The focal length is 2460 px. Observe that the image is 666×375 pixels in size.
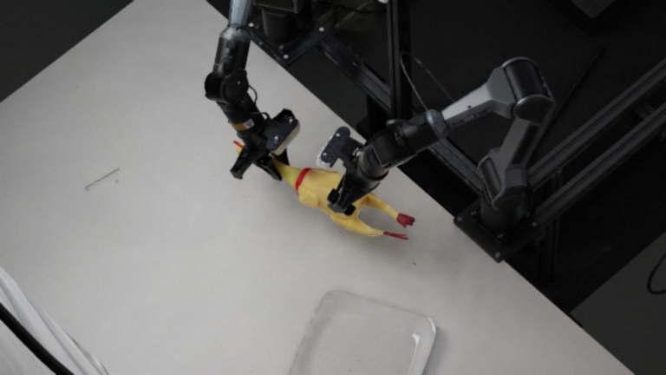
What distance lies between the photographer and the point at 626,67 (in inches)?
189.81

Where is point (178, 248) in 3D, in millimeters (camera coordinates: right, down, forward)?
(-291, 115, 4631)

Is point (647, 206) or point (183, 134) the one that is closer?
point (183, 134)

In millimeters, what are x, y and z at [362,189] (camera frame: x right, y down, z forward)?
(54, 4, 4408)

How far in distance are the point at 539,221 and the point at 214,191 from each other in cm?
62.1

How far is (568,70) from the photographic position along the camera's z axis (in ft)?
15.824

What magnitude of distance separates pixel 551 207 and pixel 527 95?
1.592ft

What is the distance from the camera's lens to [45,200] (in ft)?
15.438

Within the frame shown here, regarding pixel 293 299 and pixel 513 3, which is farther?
pixel 513 3

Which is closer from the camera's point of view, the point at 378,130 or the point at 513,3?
the point at 513,3

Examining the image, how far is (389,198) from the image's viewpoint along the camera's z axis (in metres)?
4.661

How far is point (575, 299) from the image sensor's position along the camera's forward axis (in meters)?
5.284

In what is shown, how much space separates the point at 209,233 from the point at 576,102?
762mm

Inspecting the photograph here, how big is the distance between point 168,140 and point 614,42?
89.9 cm

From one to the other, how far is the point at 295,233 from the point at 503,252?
1.292 ft

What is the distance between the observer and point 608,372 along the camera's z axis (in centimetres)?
443.9

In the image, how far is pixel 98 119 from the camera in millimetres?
4796

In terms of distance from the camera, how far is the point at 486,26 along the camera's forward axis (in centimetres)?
488.5

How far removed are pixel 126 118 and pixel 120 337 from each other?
0.483m

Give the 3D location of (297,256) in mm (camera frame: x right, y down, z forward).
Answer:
(-66, 129, 4606)

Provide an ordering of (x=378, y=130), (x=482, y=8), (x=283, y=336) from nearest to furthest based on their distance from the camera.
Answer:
1. (x=283, y=336)
2. (x=482, y=8)
3. (x=378, y=130)

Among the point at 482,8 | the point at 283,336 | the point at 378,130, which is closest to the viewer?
the point at 283,336

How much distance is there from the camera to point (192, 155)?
15.545 feet
